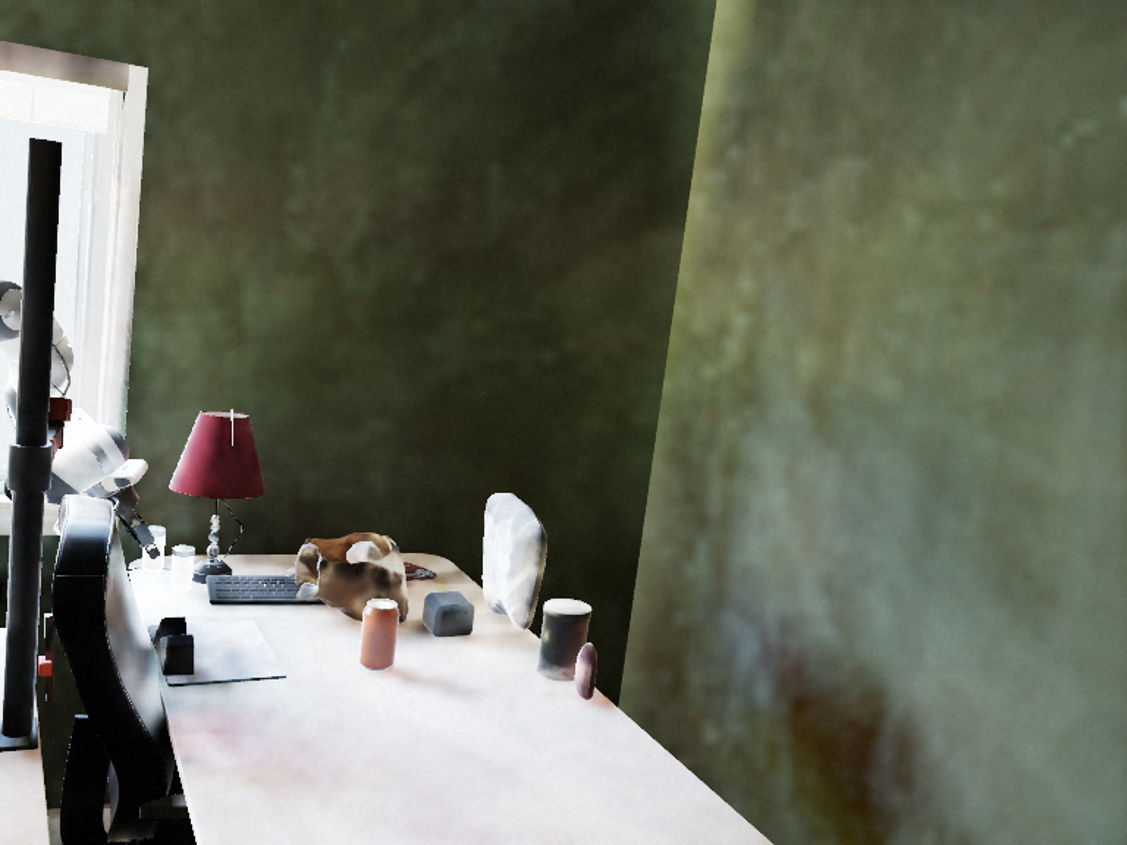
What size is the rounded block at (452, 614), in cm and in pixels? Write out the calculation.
Actual size ≈ 11.1 cm
Edges: (422, 614), (473, 614)
Size in pixels = 473 − 422 = 51 px
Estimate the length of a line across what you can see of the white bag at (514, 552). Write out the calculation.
Actual size ≈ 26.1 cm
Edges: (512, 623), (517, 497)
Size in pixels = √((517 − 512)² + (623 − 497)²) = 126 px
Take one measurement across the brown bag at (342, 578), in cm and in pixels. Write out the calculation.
Actual size ≈ 22.7 cm
Edges: (295, 578), (404, 578)
Size in pixels = 404 − 295 = 109 px
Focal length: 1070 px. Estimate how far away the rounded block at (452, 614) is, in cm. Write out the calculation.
Depth = focal length × actual size ÷ size in pixels = 1070 × 11.1 ÷ 51 = 232.9 cm
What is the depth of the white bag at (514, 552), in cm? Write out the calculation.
Depth = focal length × actual size ÷ size in pixels = 1070 × 26.1 ÷ 126 = 221.6 cm
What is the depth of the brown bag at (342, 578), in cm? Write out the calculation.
Depth = focal length × actual size ÷ size in pixels = 1070 × 22.7 ÷ 109 = 222.8 cm
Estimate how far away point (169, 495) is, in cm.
250.3
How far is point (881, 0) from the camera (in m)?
2.316
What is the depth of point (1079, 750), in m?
1.813
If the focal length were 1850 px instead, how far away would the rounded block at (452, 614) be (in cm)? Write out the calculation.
Depth = focal length × actual size ÷ size in pixels = 1850 × 11.1 ÷ 51 = 402.6 cm
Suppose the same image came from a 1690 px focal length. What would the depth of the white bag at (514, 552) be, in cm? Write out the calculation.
Depth = focal length × actual size ÷ size in pixels = 1690 × 26.1 ÷ 126 = 350.1 cm
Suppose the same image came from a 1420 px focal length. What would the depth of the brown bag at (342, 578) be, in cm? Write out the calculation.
Depth = focal length × actual size ÷ size in pixels = 1420 × 22.7 ÷ 109 = 295.7 cm
